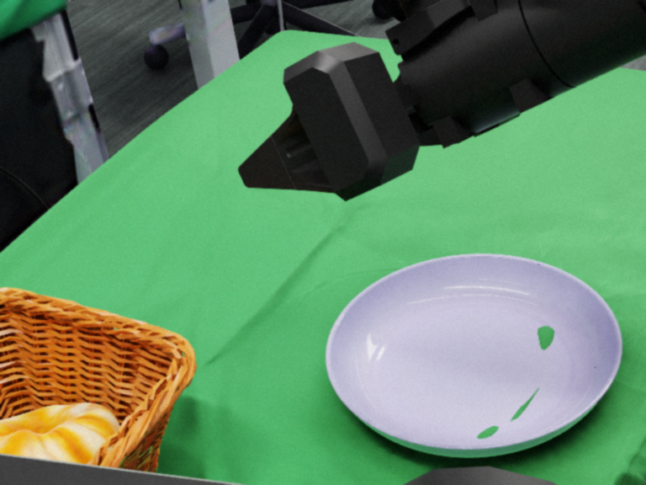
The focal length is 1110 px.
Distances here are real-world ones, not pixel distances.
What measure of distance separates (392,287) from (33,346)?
261 millimetres

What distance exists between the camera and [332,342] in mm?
775

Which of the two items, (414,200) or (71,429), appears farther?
(414,200)

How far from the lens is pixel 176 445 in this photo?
75.2 cm

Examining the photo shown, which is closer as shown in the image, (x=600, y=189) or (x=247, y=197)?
(x=600, y=189)

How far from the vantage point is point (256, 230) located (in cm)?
95.0

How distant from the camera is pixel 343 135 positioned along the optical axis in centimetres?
45.8

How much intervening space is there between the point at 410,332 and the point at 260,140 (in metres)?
0.339

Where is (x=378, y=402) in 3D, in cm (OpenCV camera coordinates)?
(3.8, 10.8, 75.1)

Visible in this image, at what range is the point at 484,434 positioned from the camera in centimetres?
71.4

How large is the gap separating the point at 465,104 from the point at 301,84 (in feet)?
0.276

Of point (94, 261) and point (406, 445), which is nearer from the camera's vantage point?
point (406, 445)

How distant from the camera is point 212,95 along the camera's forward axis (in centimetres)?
116.8

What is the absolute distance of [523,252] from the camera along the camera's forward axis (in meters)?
0.871

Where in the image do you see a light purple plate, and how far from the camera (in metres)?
(450, 356), 0.780 metres

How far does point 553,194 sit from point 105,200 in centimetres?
40.5

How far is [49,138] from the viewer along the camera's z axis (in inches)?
55.55

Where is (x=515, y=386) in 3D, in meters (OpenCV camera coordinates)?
(0.129, 0.096, 0.747)
